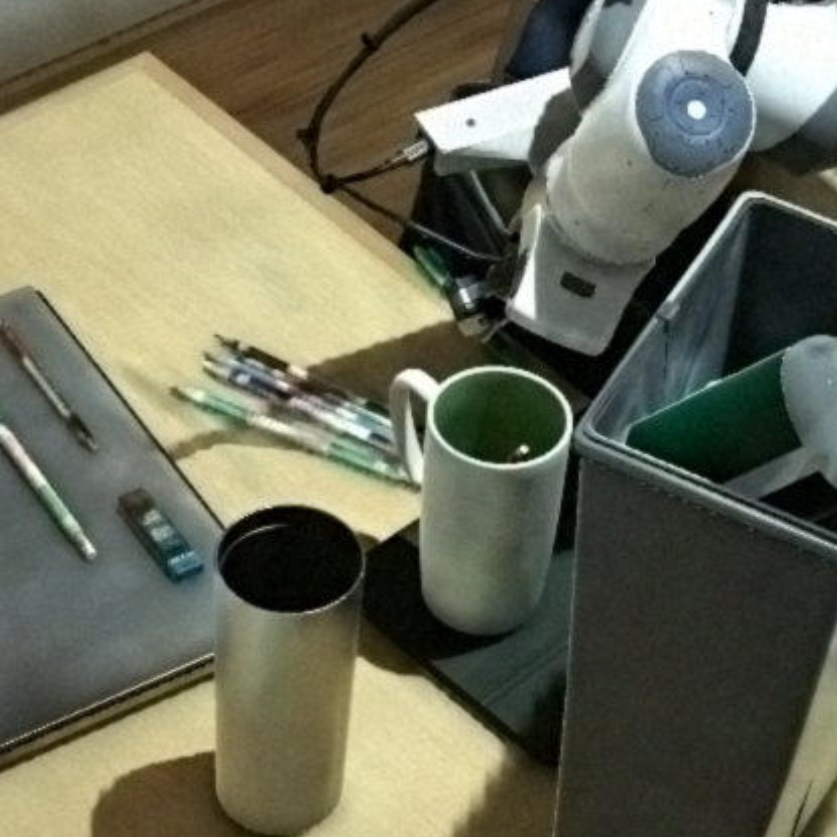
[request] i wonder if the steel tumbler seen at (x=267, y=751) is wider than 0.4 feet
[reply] No
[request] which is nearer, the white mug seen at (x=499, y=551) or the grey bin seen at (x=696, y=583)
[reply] The grey bin
